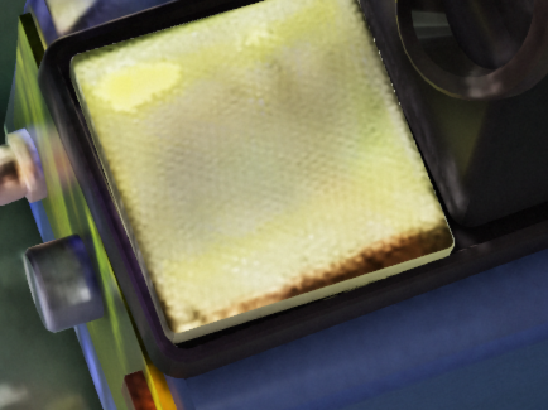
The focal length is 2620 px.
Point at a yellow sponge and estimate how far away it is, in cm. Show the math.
Pixel: (255, 148)
Endpoints: (210, 16), (313, 299)
Size in pixels = √((313 − 210)² + (299 − 16)²) = 301 px
True size ≈ 7.3 cm
Depth = focal length × true size / size in pixels = 2620 × 7.3 / 301 = 63.5 cm
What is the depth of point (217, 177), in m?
0.603
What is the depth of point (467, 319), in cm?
61.8
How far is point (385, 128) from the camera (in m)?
0.613
